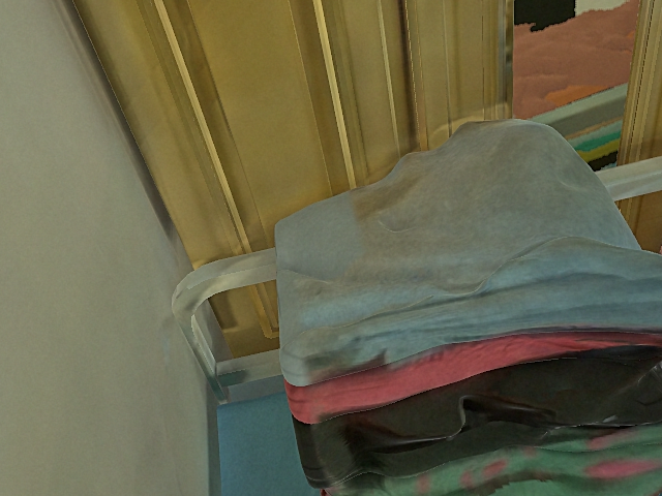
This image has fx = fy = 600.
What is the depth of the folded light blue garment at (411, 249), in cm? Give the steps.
Physical size ≈ 30.8 cm
Edges: (276, 269), (624, 220)
Apparent size = sqrt((624 - 276)^2 + (269 - 220)^2) = 351 px
Distance from the camera = focal length * physical size / apparent size = 600 * 30.8 / 351 = 52.6 cm
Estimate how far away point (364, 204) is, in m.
0.593
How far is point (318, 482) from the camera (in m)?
0.473
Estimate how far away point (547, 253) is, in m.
0.412
